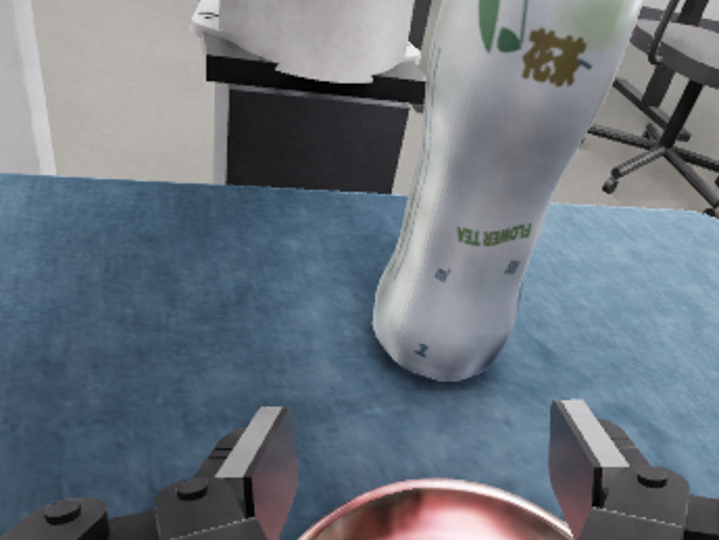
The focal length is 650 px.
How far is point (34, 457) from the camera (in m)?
0.22
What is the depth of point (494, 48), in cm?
19.5
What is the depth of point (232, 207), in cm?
35.5
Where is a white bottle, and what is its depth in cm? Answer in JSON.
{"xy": [457, 265], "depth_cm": 24.8}
